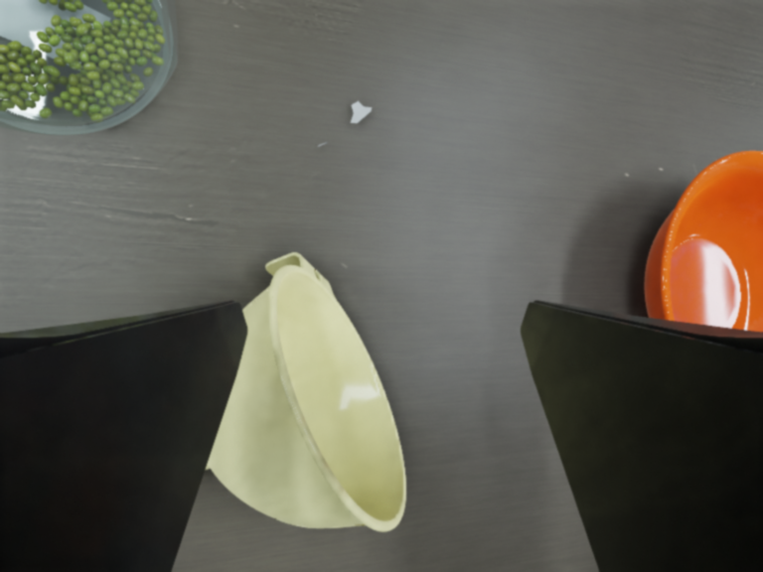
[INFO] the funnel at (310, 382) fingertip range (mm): 148
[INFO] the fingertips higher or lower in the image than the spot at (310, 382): higher
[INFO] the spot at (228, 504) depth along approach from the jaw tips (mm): 11
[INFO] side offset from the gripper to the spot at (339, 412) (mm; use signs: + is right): -24
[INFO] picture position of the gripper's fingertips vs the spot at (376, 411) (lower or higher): higher
